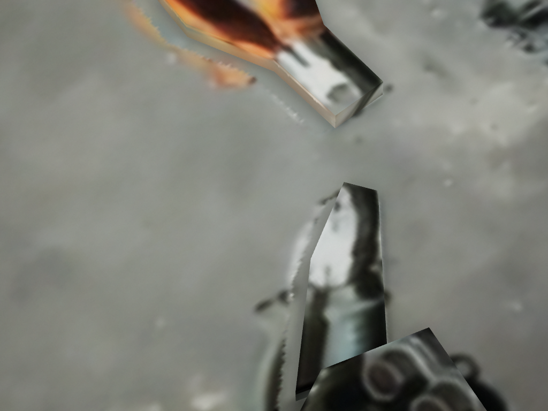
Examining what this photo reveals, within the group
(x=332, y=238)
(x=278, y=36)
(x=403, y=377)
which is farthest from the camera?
(x=278, y=36)

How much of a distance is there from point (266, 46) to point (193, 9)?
5.6cm

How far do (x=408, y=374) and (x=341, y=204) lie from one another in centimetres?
13.5

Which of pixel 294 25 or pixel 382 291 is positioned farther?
pixel 294 25

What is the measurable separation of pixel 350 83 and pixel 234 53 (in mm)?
81

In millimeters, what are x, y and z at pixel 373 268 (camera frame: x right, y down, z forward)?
(58, 37, 1134)

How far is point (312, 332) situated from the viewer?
1.11m

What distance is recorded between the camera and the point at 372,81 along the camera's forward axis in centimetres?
120.5

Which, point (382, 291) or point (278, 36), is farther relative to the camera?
point (278, 36)

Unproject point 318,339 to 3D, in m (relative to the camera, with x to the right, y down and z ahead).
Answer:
(0.026, 0.077, 1.110)

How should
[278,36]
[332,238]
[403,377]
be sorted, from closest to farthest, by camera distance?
1. [403,377]
2. [332,238]
3. [278,36]

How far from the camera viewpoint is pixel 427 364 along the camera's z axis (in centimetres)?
107.1

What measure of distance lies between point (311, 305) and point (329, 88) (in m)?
0.15

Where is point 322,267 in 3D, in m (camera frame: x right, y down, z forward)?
(0.029, 0.036, 1.136)

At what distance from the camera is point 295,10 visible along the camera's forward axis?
4.056ft

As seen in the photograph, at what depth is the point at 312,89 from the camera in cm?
120.3

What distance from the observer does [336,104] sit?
3.924 ft

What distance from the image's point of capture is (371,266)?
1.14 meters

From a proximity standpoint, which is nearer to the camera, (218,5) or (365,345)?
(365,345)

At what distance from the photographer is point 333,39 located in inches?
48.17

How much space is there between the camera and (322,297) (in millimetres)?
1125

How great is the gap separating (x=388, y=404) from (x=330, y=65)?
251 millimetres

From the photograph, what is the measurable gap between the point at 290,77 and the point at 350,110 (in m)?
0.04
